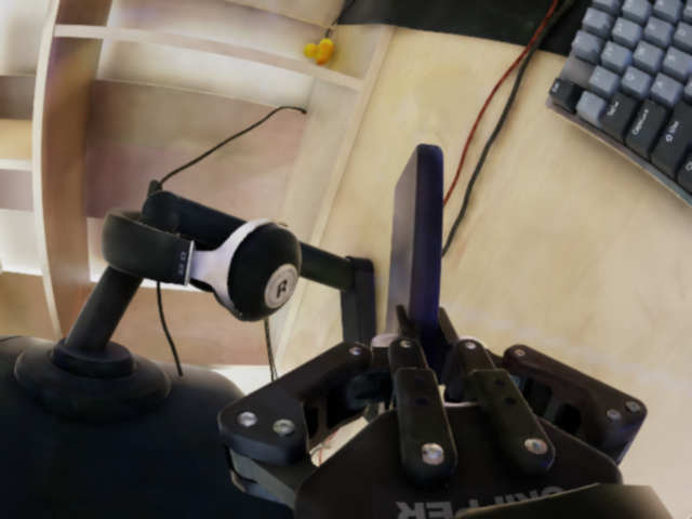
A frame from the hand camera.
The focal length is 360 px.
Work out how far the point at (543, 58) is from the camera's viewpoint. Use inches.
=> The depth is 9.0 inches.
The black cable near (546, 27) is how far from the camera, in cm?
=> I'd estimate 21.3 centimetres.
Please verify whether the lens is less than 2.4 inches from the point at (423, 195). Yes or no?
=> no
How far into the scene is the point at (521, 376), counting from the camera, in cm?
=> I'd say 11.3 centimetres.
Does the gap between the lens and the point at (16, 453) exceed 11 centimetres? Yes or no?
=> yes
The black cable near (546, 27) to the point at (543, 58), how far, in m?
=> I'd say 0.028 metres.
